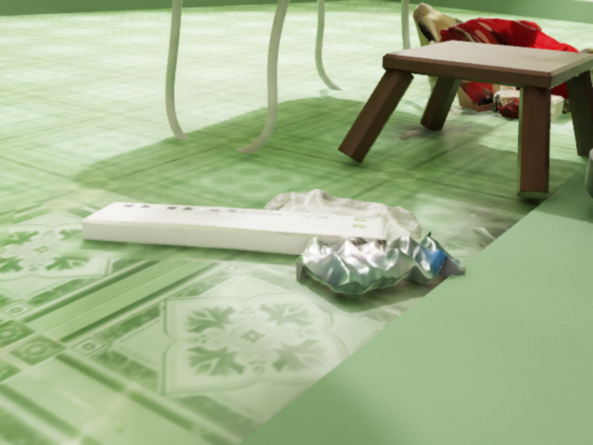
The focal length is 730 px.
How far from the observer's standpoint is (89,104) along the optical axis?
1.517 metres

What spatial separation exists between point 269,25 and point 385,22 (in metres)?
0.511

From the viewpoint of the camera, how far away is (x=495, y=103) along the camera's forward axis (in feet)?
4.872

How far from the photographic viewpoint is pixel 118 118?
55.40 inches

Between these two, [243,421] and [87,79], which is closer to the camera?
[243,421]

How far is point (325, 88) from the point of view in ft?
5.623

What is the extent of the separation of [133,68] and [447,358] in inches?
60.20

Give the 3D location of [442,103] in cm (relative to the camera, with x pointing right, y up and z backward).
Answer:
(26.2, 21.3, -131.5)

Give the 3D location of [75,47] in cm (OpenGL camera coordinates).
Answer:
(-68.1, 53.8, -226.1)

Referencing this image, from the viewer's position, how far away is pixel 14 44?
231.6 cm

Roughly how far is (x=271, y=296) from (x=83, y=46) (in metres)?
1.796

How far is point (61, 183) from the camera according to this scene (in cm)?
103.7

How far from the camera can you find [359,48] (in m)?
2.337

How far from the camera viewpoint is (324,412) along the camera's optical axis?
53.5cm

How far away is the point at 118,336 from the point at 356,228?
0.298 metres

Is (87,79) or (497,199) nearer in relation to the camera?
(497,199)

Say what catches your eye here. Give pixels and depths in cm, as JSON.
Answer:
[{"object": "white power strip", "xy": [124, 218], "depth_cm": 84.0}, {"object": "brown stool", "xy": [558, 70], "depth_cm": 101.2}, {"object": "silver foil bag", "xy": [321, 262], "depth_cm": 74.5}]
